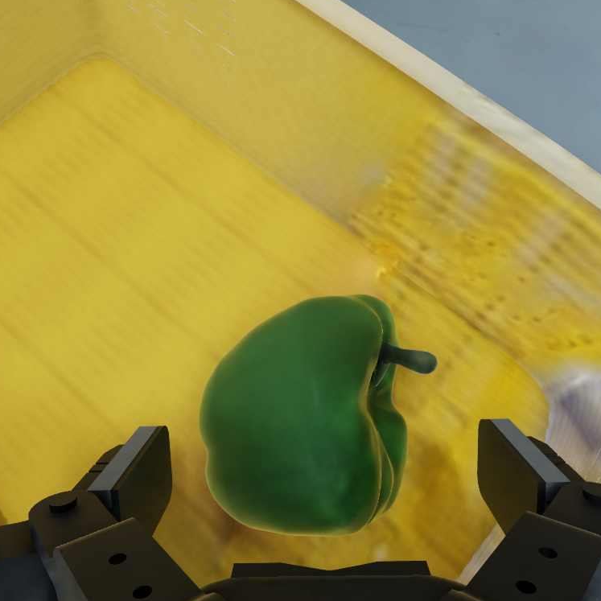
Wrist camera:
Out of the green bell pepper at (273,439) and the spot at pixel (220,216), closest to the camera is the green bell pepper at (273,439).
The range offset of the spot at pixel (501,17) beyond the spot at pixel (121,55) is 1402 millimetres.
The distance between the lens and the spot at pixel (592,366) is 180 millimetres.
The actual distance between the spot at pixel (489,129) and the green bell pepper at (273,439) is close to 117 millimetres.
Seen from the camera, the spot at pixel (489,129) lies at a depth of 166 millimetres.
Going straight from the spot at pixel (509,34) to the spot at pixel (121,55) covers 1724 millimetres.
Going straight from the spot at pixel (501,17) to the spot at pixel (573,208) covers 1813 millimetres.
